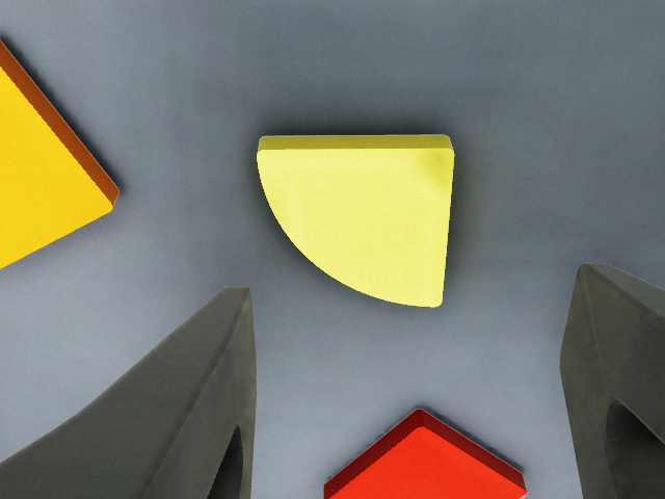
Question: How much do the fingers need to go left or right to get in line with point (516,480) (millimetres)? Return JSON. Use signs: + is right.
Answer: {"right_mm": 22}

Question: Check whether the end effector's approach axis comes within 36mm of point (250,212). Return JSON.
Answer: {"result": true}

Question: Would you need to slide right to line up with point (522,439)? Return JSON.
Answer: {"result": true}

